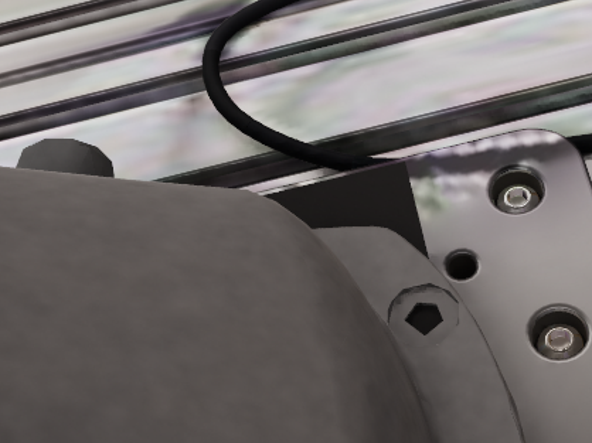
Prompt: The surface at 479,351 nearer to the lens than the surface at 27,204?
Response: Nope

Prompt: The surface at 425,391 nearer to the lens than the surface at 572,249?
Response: Yep

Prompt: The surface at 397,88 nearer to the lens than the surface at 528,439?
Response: Nope

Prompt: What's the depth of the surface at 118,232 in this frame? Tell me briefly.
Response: Measured from the camera, the surface at 118,232 is 27.1 centimeters away.

